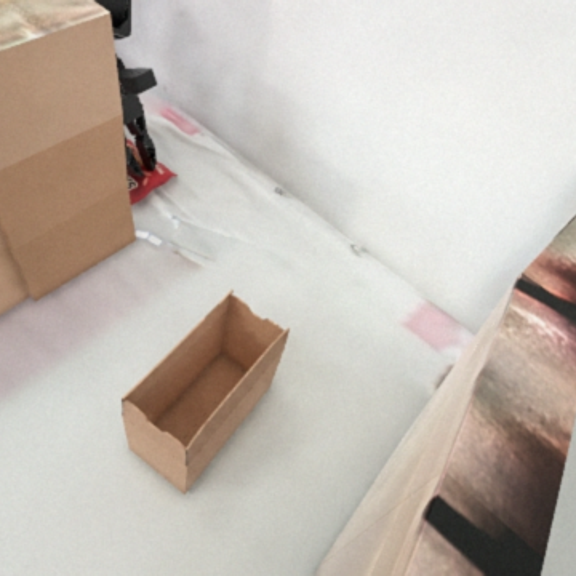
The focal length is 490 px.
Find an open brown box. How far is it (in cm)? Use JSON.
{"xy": [173, 405], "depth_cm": 76.8}
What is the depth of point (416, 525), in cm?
33.6
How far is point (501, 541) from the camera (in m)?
0.33
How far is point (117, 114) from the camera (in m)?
0.71
